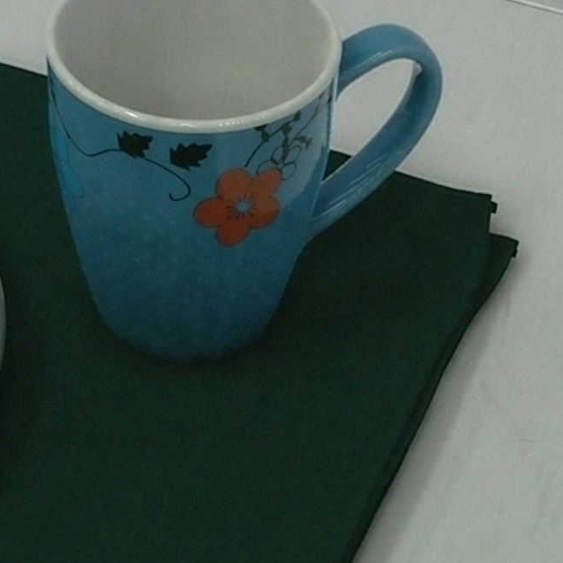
The Euclidean distance from the blue mug located at (211, 161) to point (415, 397) measures 9.9 cm.
From the viewpoint of this photo, the blue mug located at (211, 161) is 51.2 cm away.
The distance separating point (166, 245) and point (533, 493) is roughly 13.0 cm.
From where the picture was taken, point (92, 58) is about 56.6 cm away.
Point (92, 58) lies at a distance from point (282, 557) of about 15.8 cm.
Between point (373, 228) and point (128, 486), the one lying at greater depth is point (373, 228).
Along the camera's viewing axis, point (415, 397) is 55.9 cm out.
